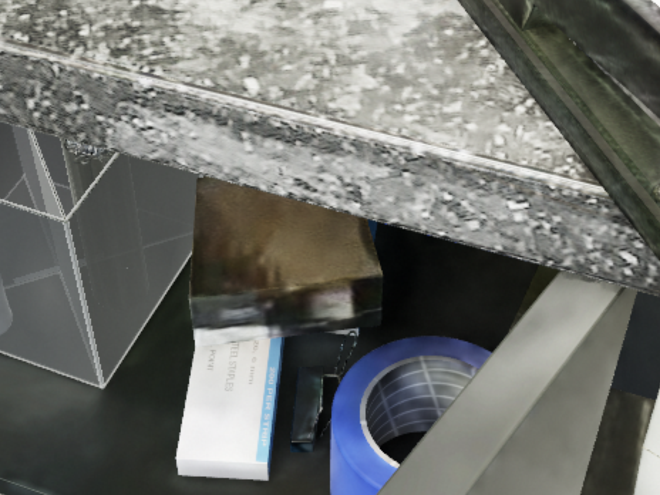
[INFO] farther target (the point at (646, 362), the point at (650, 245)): The point at (646, 362).
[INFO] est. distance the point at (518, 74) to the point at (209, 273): 39.3 cm.
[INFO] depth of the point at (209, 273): 74.2 cm.
